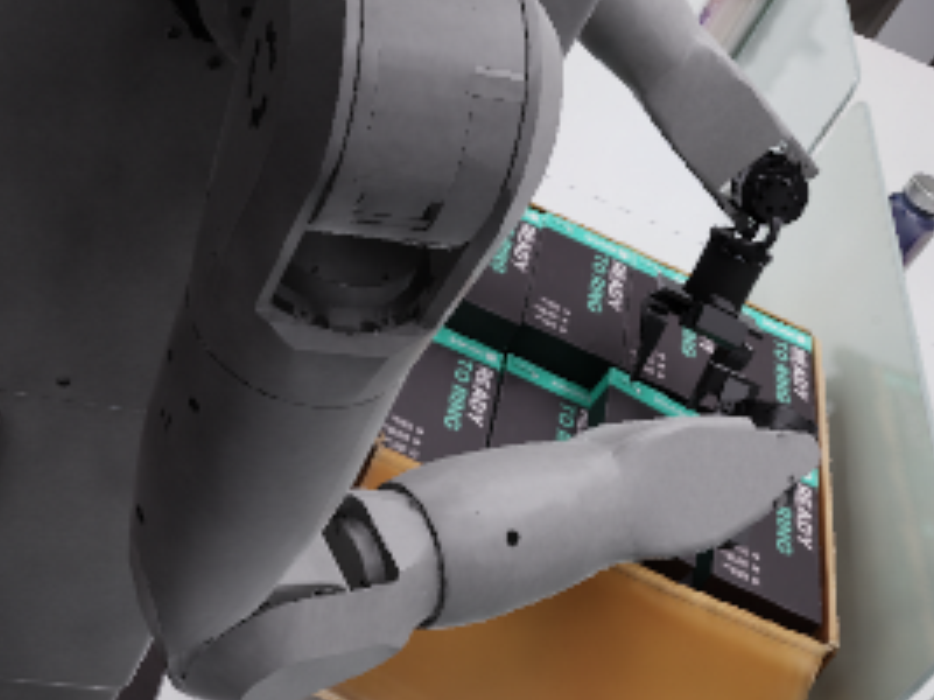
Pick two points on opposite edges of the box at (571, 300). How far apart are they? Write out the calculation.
Real span ≈ 10.8 cm
Endpoints: (528, 289), (626, 316)
Span in the image = √((626 - 528)² + (316 - 289)²) = 102 px
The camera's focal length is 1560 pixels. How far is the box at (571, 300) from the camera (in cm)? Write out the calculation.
Distance from the camera = focal length · real span / span in the image = 1560 · 10.8 / 102 = 165.2 cm
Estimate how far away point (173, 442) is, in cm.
75.2
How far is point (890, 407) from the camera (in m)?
1.553
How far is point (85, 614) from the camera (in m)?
1.059
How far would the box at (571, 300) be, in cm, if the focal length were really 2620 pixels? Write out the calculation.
Distance from the camera = focal length · real span / span in the image = 2620 · 10.8 / 102 = 277.4 cm
